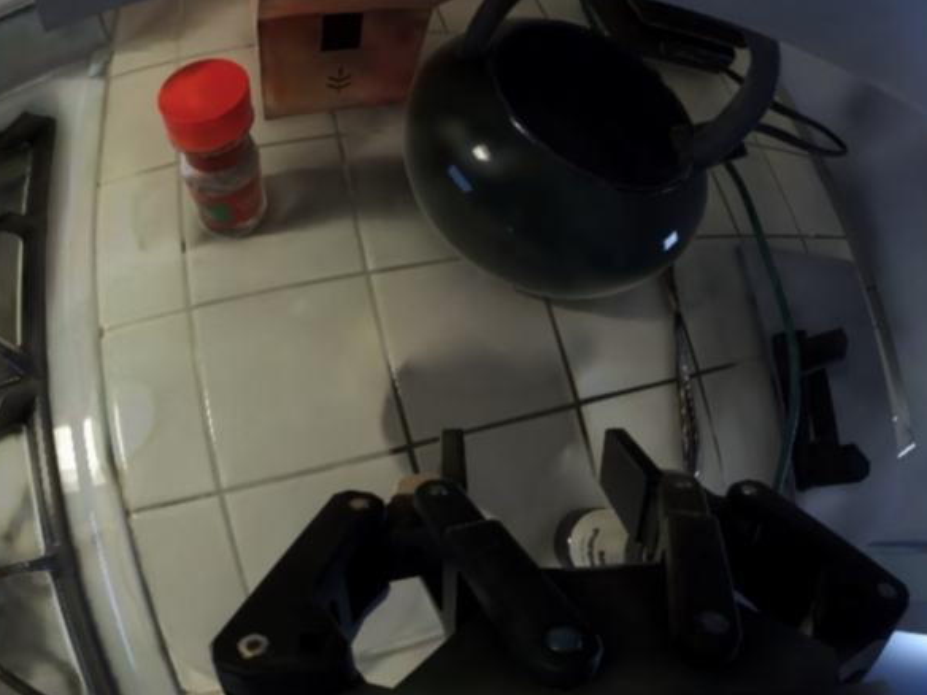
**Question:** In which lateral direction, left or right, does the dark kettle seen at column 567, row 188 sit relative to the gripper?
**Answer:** For the dark kettle seen at column 567, row 188, it's right.

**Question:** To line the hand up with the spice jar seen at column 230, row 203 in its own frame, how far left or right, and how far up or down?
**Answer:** Move the gripper 5.7 in left and 3.5 in up.

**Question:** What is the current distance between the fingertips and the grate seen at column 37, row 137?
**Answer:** 16.7 in in a straight line.

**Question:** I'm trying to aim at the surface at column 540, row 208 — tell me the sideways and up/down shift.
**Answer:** 0.8 in right and 3.2 in up, roughly.

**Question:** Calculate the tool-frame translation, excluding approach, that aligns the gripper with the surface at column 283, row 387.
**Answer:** To line the gripper up with the surface at column 283, row 387 in its own frame, it should move 4.7 in left and 0.6 in down.

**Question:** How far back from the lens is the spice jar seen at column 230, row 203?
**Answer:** Looks like 9.8 in.

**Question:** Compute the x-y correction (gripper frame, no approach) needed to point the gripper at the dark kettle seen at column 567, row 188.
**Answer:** You'd move 1.3 in right and 3.7 in up.

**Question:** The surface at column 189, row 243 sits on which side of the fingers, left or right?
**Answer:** For the surface at column 189, row 243, it's left.

